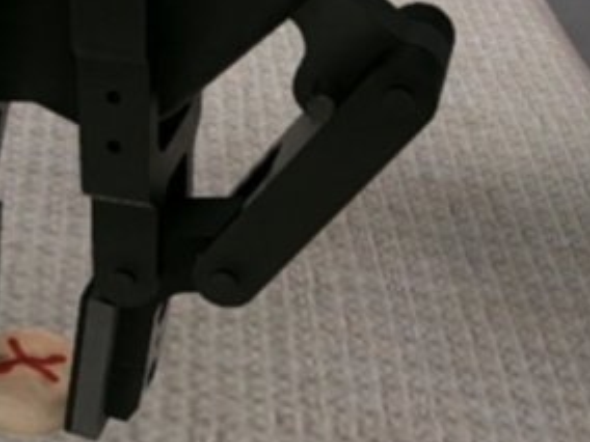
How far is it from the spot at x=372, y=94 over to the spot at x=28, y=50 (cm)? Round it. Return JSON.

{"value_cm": 6}

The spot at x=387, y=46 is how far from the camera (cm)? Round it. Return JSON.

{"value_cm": 21}

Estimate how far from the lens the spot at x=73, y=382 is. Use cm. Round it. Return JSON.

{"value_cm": 25}

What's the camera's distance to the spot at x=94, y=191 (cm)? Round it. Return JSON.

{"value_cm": 22}

